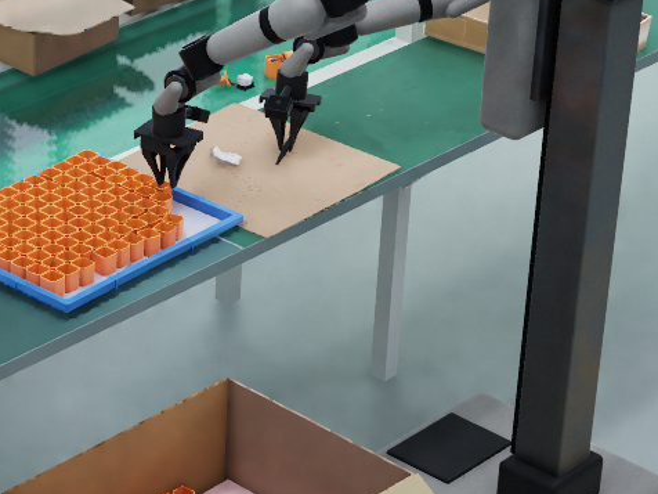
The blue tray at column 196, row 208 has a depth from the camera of 4.55 m.
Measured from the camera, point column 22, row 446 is 5.30 m away.
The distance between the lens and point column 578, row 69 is 4.45 m.
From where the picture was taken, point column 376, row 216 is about 6.27 m away.
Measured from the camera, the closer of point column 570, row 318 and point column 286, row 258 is point column 570, row 318.
